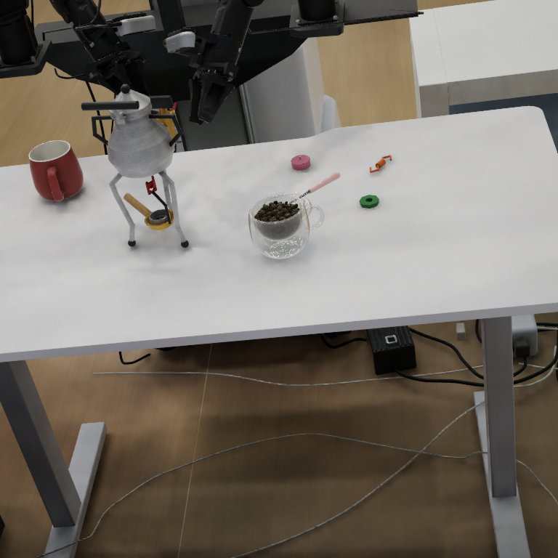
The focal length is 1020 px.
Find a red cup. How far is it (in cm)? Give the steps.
Position in the image: (49, 163)
Opposite edges: (44, 142), (66, 198)
Size in pixels = √((66 - 44)² + (198 - 142)²) = 60 px
True size ≈ 11.9 cm
Depth = focal length · true size / size in pixels = 1020 · 11.9 / 60 = 202.3 cm
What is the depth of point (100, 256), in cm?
176.1
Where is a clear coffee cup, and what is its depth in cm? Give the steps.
Position in the image: (296, 234)
Opposite edges: (258, 250), (300, 198)
Size in pixels = √((300 - 258)² + (250 - 198)²) = 67 px
True size ≈ 10.7 cm
Depth = focal length · true size / size in pixels = 1020 · 10.7 / 67 = 162.9 cm
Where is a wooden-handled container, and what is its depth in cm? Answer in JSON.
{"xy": [168, 224], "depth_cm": 173.6}
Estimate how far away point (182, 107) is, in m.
2.383
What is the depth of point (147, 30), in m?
1.754
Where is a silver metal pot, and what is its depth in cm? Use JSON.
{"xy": [145, 155], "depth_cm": 162.7}
